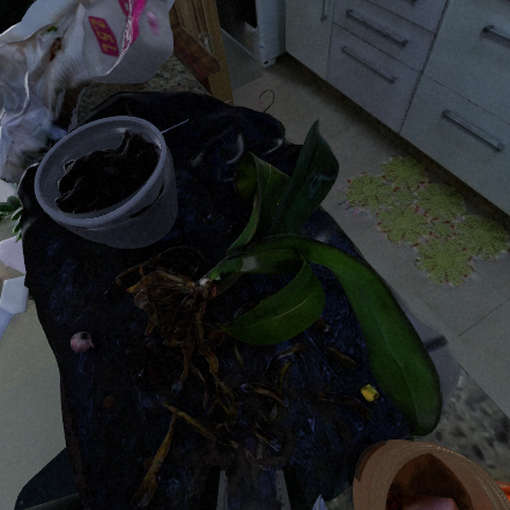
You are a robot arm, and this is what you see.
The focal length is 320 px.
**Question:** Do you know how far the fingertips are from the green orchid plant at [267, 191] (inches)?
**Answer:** 11.8

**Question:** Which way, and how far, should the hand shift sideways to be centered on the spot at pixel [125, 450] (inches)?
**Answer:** left 4.5

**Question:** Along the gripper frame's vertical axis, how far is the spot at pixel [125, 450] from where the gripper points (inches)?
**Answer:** down 3.0

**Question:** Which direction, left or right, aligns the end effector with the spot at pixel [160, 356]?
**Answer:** left

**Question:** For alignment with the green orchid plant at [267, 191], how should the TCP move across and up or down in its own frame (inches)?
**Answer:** right 1.1 / up 7.3

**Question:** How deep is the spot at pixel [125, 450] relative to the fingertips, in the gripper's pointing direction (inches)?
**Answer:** 6.9

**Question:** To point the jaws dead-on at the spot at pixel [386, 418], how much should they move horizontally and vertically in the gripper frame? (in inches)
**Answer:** right 4.9 / down 1.5

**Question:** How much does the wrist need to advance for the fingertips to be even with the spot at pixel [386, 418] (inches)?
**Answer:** 6.2

